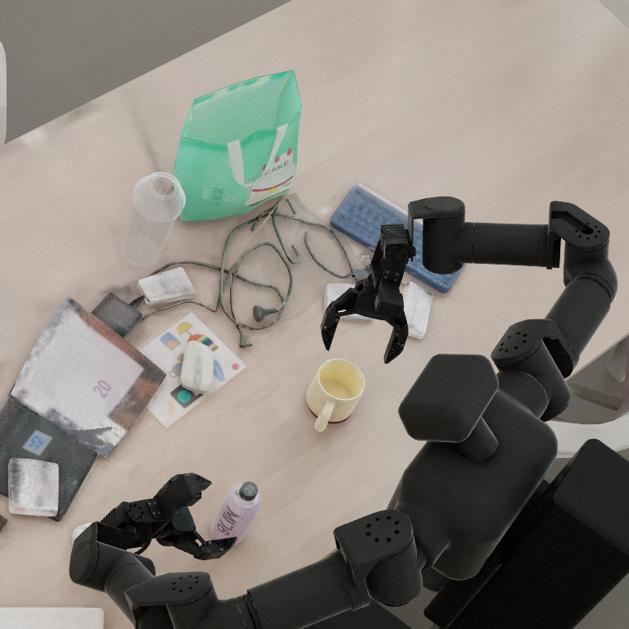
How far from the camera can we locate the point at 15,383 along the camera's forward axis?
132.16 inches

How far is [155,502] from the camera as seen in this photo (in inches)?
121.64

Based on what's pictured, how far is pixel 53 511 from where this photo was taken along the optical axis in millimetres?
3239

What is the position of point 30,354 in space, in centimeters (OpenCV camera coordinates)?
(-51.5, 7.2, 338.2)

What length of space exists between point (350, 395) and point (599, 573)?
33.61 inches

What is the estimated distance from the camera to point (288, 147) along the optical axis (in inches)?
142.47

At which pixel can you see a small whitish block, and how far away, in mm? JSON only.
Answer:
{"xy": [160, 291], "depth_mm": 3546}

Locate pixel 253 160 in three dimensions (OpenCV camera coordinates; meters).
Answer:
(-0.116, -0.292, 3.541)

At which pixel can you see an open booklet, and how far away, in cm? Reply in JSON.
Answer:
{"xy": [83, 358], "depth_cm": 340.9}

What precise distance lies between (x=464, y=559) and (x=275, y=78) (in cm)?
115.2

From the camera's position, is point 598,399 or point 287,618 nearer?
point 287,618

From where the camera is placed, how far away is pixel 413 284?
3.711 meters

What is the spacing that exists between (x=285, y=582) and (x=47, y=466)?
2.194ft

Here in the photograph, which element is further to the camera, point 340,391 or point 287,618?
point 340,391

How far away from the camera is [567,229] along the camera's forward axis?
10.619 feet

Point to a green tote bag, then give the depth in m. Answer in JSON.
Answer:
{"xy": [238, 142], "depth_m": 3.483}

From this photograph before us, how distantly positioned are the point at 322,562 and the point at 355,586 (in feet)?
0.212

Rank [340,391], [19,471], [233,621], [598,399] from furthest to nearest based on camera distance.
[598,399], [340,391], [19,471], [233,621]

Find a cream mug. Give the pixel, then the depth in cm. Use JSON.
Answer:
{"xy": [332, 392], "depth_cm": 354.4}

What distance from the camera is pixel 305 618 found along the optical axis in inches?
109.12

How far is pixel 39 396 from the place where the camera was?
3.360 m
